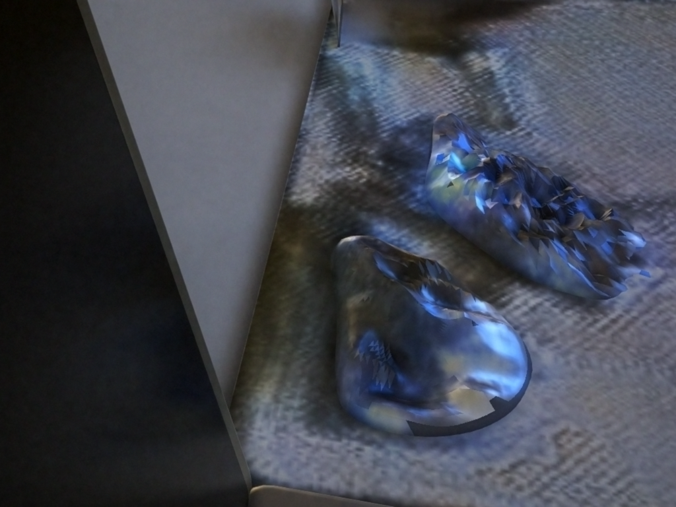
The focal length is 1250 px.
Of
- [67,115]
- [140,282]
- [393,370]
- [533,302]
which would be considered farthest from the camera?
[533,302]

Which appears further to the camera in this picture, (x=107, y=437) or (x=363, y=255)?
(x=363, y=255)

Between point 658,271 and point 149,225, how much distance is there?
225 mm

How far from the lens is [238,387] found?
399mm

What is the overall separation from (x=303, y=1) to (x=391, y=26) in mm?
48

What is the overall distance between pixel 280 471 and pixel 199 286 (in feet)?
0.289

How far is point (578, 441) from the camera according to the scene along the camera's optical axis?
0.391m

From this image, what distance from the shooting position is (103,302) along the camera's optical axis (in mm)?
261

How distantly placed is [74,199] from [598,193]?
274 millimetres

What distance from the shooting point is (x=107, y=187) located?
26.5 cm

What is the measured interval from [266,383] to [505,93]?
0.184 m

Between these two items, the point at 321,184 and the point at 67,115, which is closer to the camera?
the point at 67,115

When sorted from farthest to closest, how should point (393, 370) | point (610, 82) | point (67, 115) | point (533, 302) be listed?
1. point (610, 82)
2. point (533, 302)
3. point (393, 370)
4. point (67, 115)

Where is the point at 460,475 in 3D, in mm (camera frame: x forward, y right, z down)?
(380, 37, 67)

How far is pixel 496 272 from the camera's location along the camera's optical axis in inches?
17.43

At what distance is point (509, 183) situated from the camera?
46.3 cm

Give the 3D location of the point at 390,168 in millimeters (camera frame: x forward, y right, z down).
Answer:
(480, 20, -33)

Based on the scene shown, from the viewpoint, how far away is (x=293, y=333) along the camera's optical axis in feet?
1.368

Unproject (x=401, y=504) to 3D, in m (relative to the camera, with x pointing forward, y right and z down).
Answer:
(0.371, 0.019, 0.074)

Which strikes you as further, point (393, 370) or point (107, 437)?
point (393, 370)

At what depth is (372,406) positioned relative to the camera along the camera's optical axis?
15.34 inches

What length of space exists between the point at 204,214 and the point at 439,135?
0.323 ft

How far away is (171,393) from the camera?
29.9 centimetres
